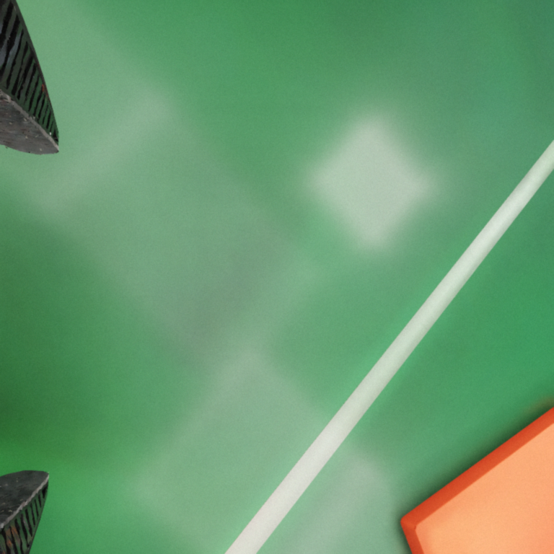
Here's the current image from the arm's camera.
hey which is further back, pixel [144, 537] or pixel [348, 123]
Farther: pixel [348, 123]
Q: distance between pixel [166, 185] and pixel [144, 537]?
I get 14.6 centimeters.
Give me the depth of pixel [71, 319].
Looks like 23.7 centimeters.
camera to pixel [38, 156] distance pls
It's roughly 23.4 centimeters from the lens.
